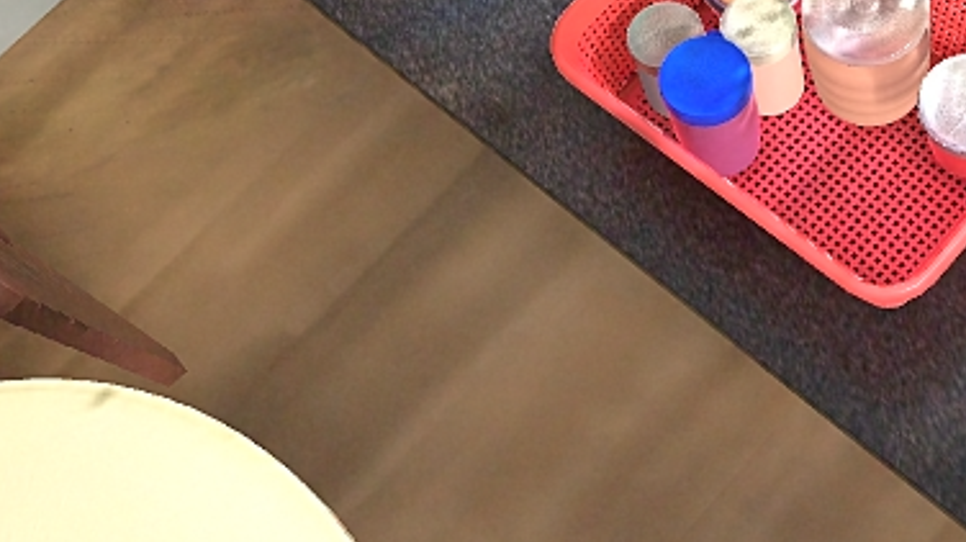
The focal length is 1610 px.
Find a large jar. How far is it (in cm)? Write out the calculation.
Pixel: (864, 70)
Edges: (804, 39), (930, 39)
Apparent span = 930 - 804 = 126 px
Real span ≈ 8.1 cm
Distance = focal length * real span / apparent span = 1610 * 8.1 / 126 = 103.5 cm
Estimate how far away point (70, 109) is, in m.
2.100
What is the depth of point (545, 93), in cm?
116.0
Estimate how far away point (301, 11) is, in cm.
210.8
